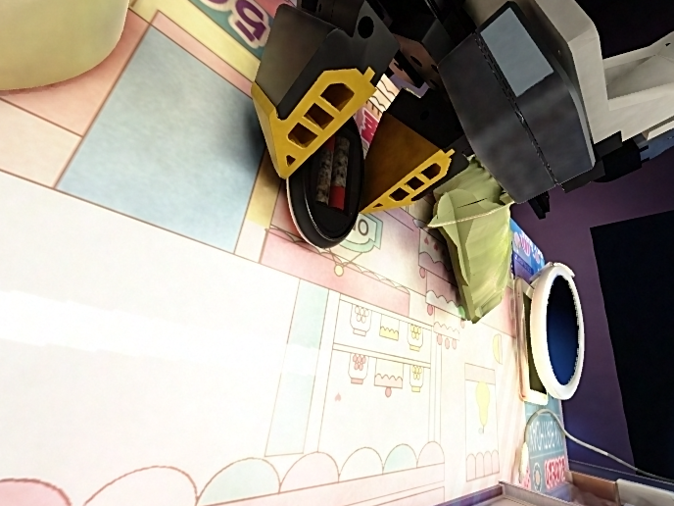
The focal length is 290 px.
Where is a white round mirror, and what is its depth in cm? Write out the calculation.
Position in the image: (551, 357)
Endpoints: (555, 262), (558, 398)
Apparent span = √((558 − 555)² + (398 − 262)²) = 136 px
True span ≈ 16.8 cm
Distance = focal length × true span ÷ apparent span = 290 × 16.8 ÷ 136 = 35.8 cm
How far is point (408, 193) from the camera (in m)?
0.18
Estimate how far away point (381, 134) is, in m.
0.18
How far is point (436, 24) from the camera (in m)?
0.10
